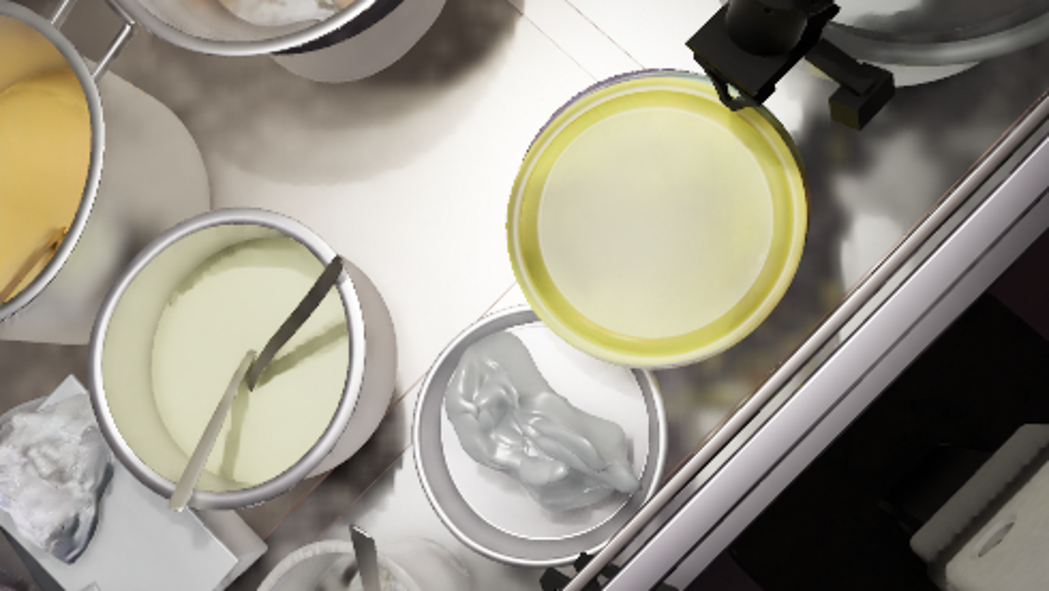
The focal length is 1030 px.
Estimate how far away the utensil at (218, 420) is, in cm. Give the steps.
Real size ~ 17.3 cm
Opposite edges: (174, 509), (254, 349)
Size in pixels = sqrt((254 - 174)**2 + (509 - 349)**2) = 179 px
Distance from the camera = focal length * real size / size in pixels = 1030 * 17.3 / 179 = 99.5 cm
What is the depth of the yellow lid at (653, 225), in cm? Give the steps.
Real size ~ 25.3 cm
Opposite edges: (550, 329), (762, 117)
Size in pixels = sqrt((762 - 550)**2 + (329 - 117)**2) = 300 px
Distance from the camera = focal length * real size / size in pixels = 1030 * 25.3 / 300 = 86.9 cm
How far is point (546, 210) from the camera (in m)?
0.921
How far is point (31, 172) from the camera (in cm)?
110.9
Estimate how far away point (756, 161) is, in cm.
87.8
